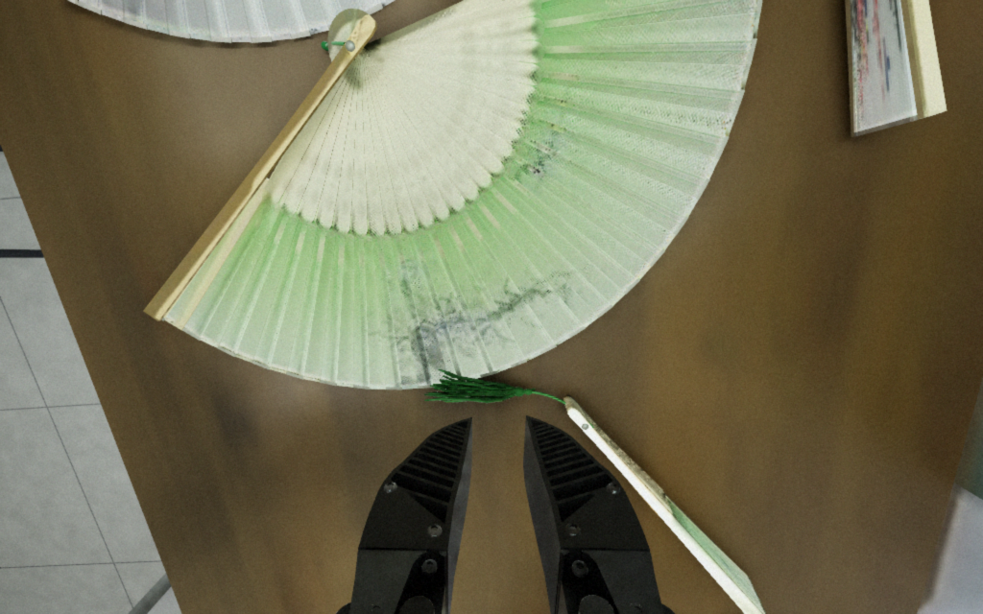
**If I want the fingers aimed exactly at the white folding fan at (889, 68), how do I shift them without going forward?**
right by 186 millimetres; up by 160 millimetres

**If I want the fingers aimed exactly at the green folding fan at (491, 235), how do I shift them without going forward?**
left by 3 millimetres; up by 81 millimetres

**If I want the fingers aimed exactly at the spot at (188, 523), how do I shift them without going forward?**
left by 238 millimetres; down by 140 millimetres

**If I want the fingers aimed exactly at the spot at (875, 328), how do I shift them without going forward?**
right by 241 millimetres; up by 23 millimetres

**If I want the fingers aimed exactly at the spot at (899, 323), how do I shift them without going forward?**
right by 255 millimetres; up by 26 millimetres

**how far is the white folding fan at (889, 68) in front of gripper along the direction its pointing**
about 63 millimetres

**How far ahead along the tool axis is the green folding fan at (491, 235) from the TCP?**
about 82 millimetres

